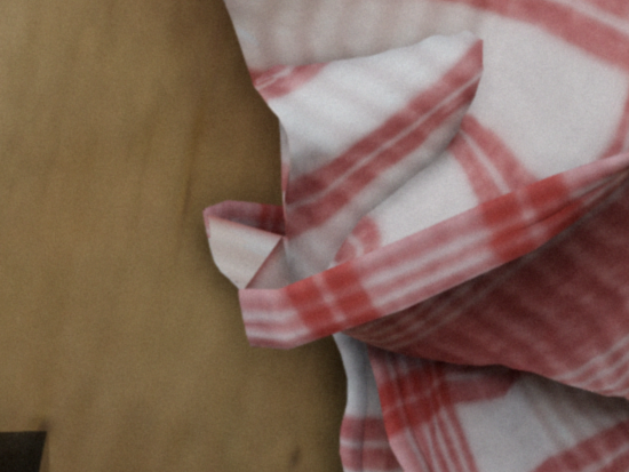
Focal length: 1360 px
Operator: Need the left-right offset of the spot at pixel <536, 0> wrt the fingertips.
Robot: Lining my fingers up with the spot at pixel <536, 0> takes a sideways move of 2.1 cm right.
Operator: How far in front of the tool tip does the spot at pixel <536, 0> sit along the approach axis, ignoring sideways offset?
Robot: The axial distance from the jaws to the spot at pixel <536, 0> is 2.9 cm.
